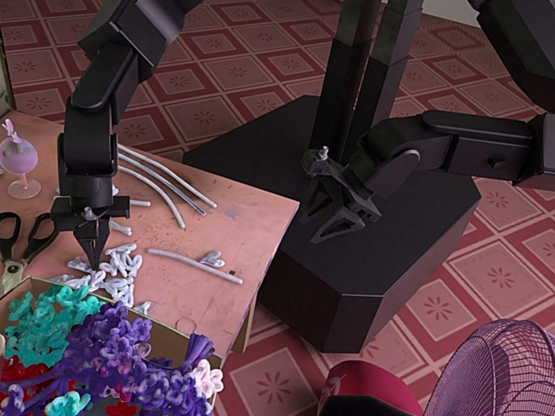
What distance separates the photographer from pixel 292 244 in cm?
119.0

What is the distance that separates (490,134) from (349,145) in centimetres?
54.3

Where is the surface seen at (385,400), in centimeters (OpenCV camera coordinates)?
(19.9, 35.4, 101.1)

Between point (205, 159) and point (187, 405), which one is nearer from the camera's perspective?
point (187, 405)

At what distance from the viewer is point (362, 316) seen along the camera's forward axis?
1.158 metres

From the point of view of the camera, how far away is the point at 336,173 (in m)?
0.757

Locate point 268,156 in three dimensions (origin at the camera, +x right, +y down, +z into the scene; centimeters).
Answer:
(-2.4, -13.2, 141.0)

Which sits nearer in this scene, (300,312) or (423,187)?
(300,312)

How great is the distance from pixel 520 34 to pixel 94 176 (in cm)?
62.3

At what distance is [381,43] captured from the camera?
1.097 metres

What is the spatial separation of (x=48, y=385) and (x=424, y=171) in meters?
1.146

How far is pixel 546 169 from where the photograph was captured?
0.713m

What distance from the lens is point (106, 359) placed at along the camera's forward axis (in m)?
0.514

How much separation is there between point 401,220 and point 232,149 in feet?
1.504

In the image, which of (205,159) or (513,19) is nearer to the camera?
(513,19)

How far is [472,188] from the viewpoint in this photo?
1.435m

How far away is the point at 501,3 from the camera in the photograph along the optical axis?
78.2 centimetres
